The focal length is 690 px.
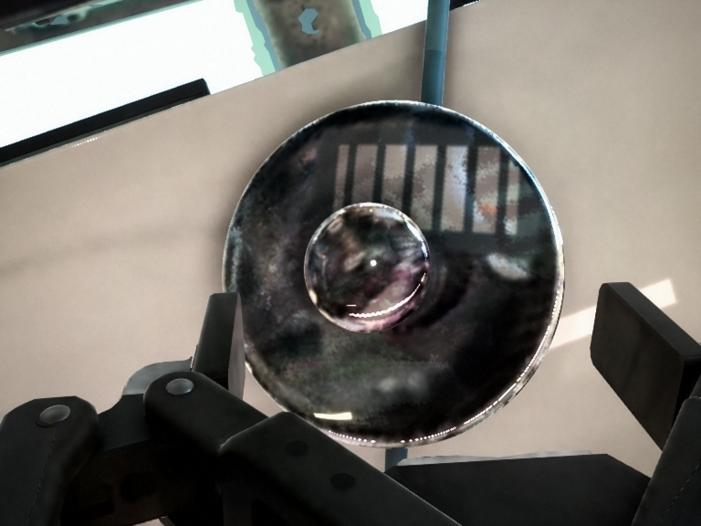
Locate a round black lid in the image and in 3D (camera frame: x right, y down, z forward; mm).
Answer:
[384,343], at (12, 29, 244)

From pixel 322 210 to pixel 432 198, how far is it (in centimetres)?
4.1

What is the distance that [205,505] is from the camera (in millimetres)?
119

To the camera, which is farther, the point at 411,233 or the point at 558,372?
the point at 558,372

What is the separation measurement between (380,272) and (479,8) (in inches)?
5.13

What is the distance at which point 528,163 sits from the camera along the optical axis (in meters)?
0.293

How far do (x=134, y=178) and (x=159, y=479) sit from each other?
19.0 cm

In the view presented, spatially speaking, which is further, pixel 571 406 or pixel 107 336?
pixel 571 406

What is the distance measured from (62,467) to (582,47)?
264 mm

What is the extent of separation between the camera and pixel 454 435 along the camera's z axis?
0.792 ft

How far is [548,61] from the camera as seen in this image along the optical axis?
0.288 meters

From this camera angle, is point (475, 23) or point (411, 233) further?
point (475, 23)

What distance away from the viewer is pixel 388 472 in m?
0.099

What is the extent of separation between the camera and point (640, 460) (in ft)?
1.029

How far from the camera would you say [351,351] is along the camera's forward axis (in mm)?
247

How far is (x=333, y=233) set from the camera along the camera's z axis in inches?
9.09

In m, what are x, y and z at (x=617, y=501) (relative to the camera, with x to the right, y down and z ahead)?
(0.036, 0.032, 0.093)

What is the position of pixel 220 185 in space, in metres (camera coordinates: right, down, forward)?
(-0.053, -0.032, 0.283)
